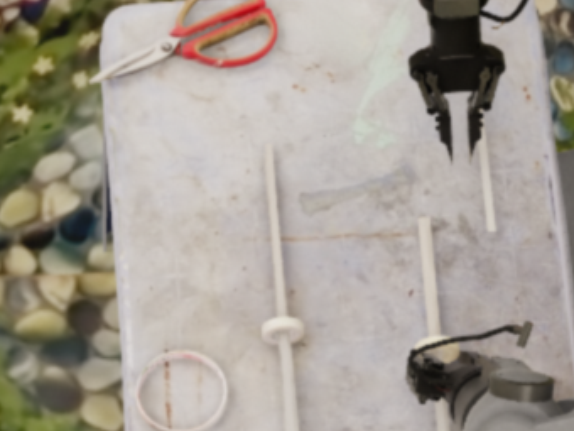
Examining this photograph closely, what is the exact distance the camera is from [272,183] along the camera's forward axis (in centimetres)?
388.6

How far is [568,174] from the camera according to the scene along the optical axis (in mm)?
4157

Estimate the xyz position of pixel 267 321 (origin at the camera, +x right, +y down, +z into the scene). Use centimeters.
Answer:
(-1.9, 10.3, 378.4)

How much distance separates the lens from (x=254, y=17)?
398.0 centimetres

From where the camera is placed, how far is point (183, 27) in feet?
13.055

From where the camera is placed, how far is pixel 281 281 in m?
3.825

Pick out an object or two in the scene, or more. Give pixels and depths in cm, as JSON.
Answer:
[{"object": "white strip", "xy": [490, 210], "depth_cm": 387.1}, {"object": "white tape roll", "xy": [267, 327], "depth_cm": 378.1}, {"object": "red scissors", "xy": [162, 46], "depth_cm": 397.0}]

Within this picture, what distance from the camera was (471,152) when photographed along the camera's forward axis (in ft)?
12.615

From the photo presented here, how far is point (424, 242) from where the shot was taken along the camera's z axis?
385.0 cm

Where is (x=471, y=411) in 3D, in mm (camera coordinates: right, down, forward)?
(164, 174, 3483)

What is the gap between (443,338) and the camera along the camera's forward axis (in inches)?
147.98
